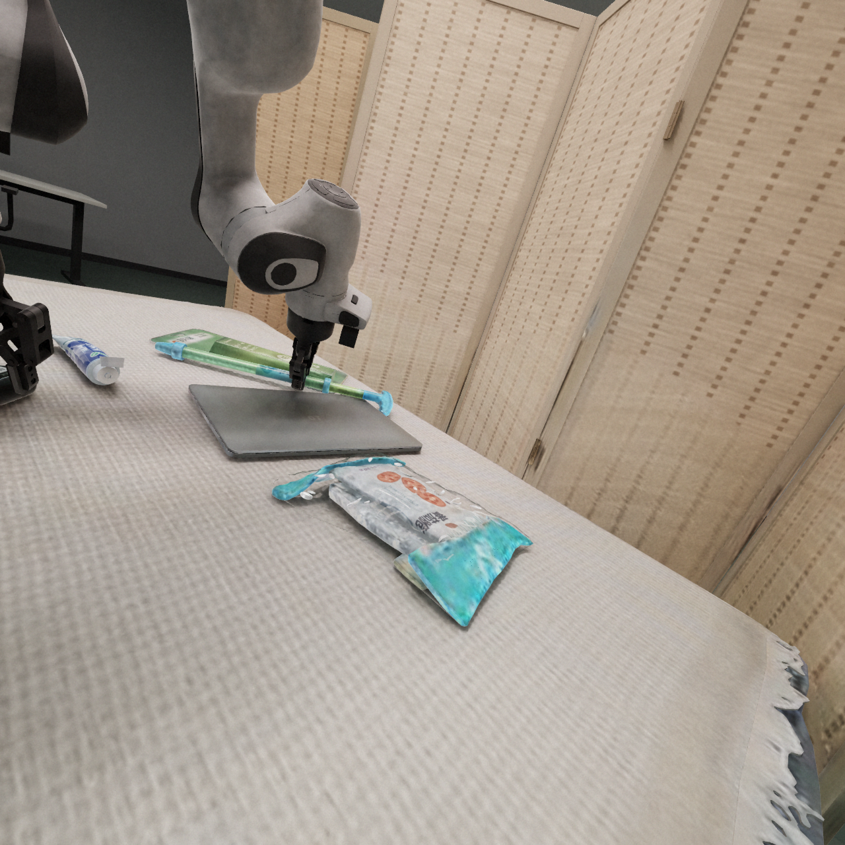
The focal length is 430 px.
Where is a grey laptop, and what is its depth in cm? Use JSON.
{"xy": [356, 428], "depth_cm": 67.2}
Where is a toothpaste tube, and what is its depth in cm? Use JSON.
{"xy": [83, 356], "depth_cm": 56.7}
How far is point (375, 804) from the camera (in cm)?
22.8
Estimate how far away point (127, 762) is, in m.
0.212
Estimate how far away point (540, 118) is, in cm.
115.0
